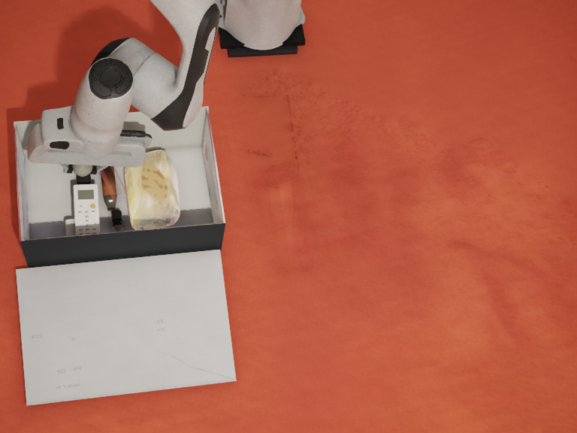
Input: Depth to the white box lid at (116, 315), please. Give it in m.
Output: 1.93 metres
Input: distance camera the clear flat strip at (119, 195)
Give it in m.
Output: 2.03 metres
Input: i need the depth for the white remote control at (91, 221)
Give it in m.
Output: 1.98 metres
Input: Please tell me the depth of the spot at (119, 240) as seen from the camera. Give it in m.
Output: 1.92 metres
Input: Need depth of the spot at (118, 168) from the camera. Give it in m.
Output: 2.09 metres
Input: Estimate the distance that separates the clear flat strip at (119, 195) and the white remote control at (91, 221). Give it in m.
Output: 0.08 metres
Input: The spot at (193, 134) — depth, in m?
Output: 2.09 metres
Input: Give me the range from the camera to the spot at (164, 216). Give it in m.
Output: 1.99 metres
